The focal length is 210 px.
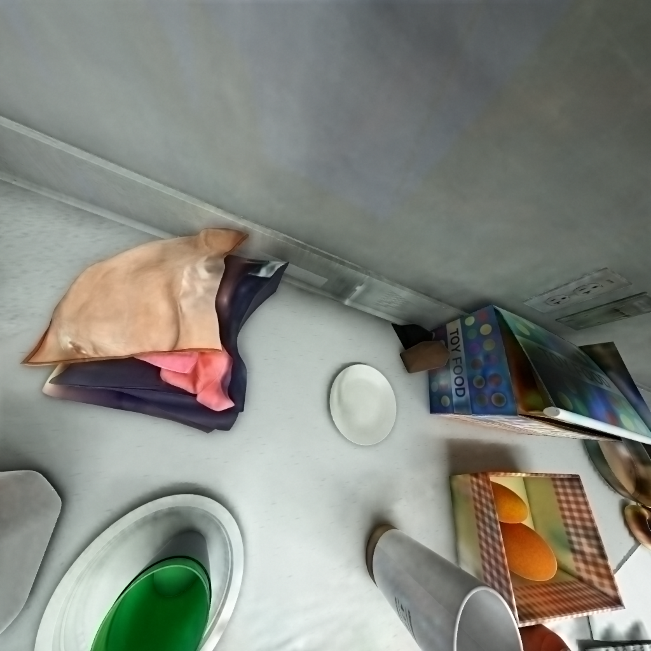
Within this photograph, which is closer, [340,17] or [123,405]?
[340,17]

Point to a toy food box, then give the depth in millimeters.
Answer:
(599, 397), 346 millimeters

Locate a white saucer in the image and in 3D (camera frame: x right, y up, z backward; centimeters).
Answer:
(370, 406), at (8.9, -15.9, -40.7)

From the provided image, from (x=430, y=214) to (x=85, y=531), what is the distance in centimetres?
56.9

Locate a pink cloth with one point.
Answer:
(191, 371)

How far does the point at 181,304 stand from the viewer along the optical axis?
0.28 m

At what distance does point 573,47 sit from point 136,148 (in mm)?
457

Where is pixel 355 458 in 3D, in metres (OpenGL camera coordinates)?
(0.052, -0.234, -0.364)

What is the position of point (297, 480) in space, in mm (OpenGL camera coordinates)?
(-44, -240, -322)

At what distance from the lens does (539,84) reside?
0.577 ft

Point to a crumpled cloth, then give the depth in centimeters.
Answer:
(174,271), 29.6 centimeters

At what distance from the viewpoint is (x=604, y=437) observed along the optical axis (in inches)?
14.34

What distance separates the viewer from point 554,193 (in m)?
0.24

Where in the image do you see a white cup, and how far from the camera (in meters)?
[428, 585], 0.224 meters

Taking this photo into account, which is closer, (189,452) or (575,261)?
(189,452)

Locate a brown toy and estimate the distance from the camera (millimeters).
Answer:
(434, 358), 414 millimeters

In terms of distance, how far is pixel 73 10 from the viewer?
18.3 cm

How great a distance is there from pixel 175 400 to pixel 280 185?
13.02 inches

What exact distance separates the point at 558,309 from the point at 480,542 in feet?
1.45

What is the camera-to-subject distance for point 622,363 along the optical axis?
41.4 cm

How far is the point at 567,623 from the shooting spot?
39.1 cm

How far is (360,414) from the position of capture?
39.3 centimetres

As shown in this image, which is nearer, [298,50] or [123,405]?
[298,50]
